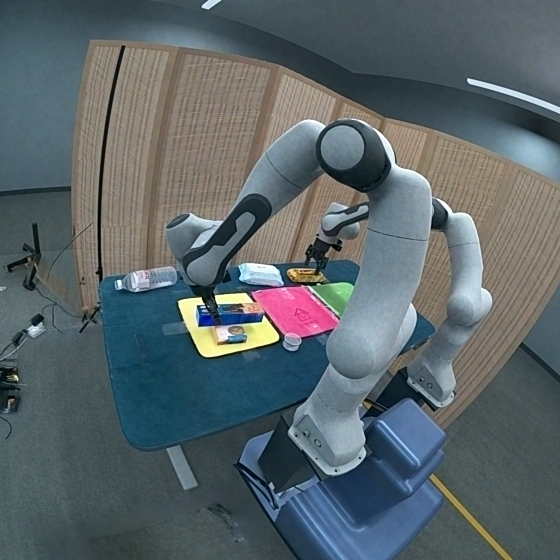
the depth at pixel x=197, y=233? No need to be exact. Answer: About 66 centimeters.
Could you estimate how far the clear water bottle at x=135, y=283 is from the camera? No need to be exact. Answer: About 91 centimeters.
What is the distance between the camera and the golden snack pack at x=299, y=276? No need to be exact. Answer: About 130 centimeters.
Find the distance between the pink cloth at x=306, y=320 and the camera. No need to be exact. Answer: About 108 centimeters.
